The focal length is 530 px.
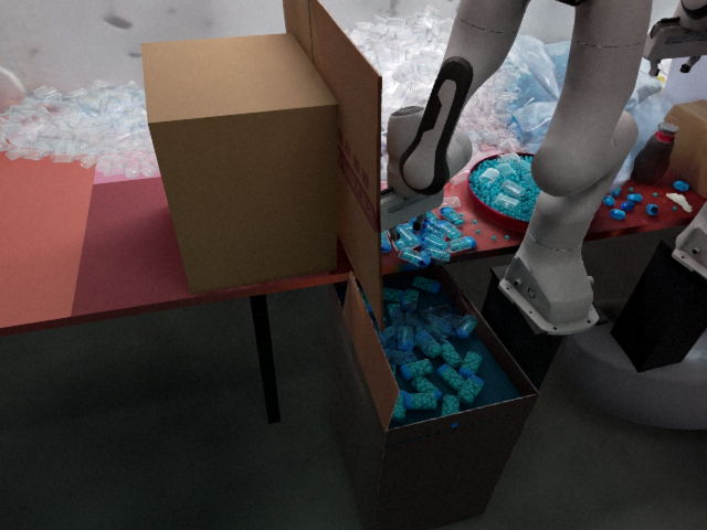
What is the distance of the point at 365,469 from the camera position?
131.3 centimetres

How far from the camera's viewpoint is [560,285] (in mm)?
1056

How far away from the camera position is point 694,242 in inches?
48.34

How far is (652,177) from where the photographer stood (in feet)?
4.770

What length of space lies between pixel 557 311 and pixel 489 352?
252 mm

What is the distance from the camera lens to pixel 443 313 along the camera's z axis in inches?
52.29

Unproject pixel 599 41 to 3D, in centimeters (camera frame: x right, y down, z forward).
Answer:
(37.6, -34.2, 80.5)

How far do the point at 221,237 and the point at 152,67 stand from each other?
349 millimetres

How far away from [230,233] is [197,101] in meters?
0.259

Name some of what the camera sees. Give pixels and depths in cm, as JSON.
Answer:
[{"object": "red round bowl", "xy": [493, 214], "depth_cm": 131.0}, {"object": "brown cardboard box", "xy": [349, 65], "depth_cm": 81.1}, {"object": "dark brown bottle", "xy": [654, 159], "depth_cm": 143.3}]

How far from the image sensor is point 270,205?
3.372 feet

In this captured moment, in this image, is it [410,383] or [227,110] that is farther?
[410,383]

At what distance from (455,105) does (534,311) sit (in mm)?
466

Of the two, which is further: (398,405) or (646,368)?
(646,368)

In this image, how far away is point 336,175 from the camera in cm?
102.3

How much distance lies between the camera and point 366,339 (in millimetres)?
1112

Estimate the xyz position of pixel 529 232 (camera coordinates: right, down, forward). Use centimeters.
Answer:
(36.2, -6.7, 108.2)

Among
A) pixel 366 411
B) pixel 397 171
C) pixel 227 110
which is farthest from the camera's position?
pixel 366 411
